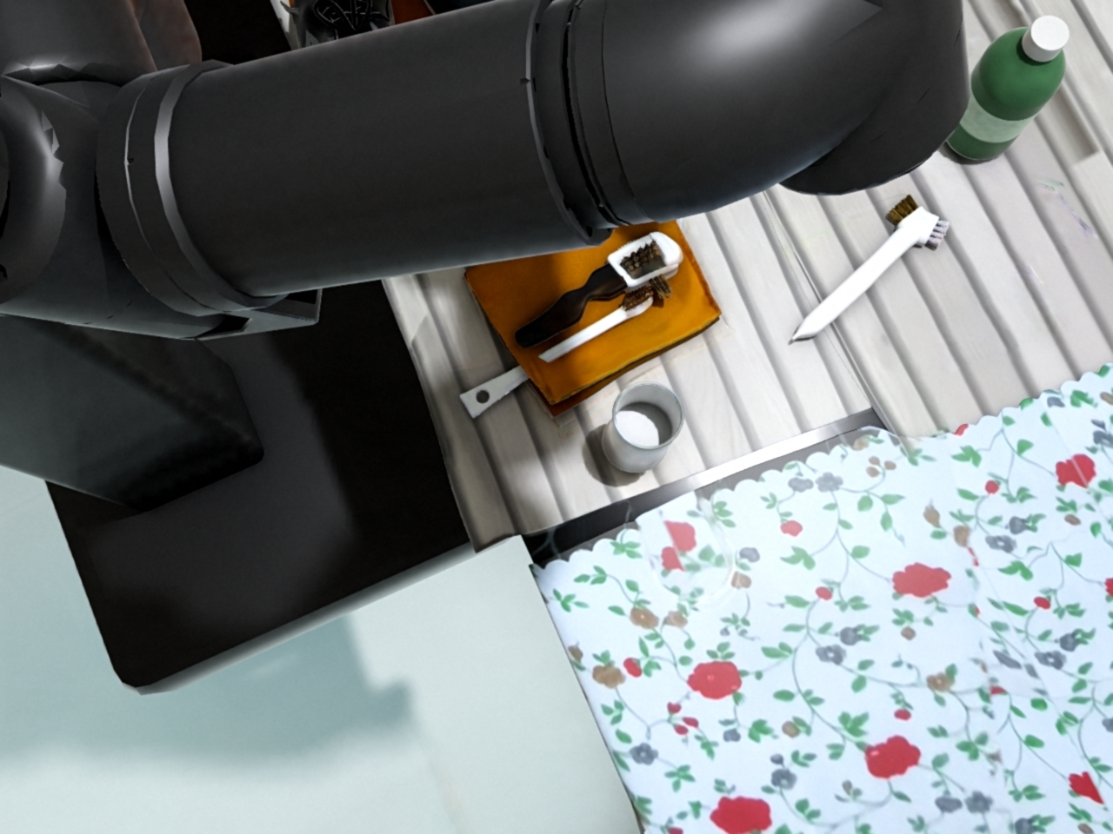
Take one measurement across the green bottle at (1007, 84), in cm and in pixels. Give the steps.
Actual size ≈ 6.4 cm
Edge pixels: (979, 60), (1039, 112)
Apparent size = sqrt((1039 - 979)^2 + (112 - 60)^2) = 79 px
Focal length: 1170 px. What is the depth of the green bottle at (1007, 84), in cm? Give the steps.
Depth = focal length * actual size / apparent size = 1170 * 6.4 / 79 = 94.8 cm
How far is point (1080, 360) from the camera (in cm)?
98.0
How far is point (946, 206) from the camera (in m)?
1.009
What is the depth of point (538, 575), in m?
0.947
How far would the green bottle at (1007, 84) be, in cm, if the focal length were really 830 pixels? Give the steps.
Depth = focal length * actual size / apparent size = 830 * 6.4 / 79 = 67.2 cm
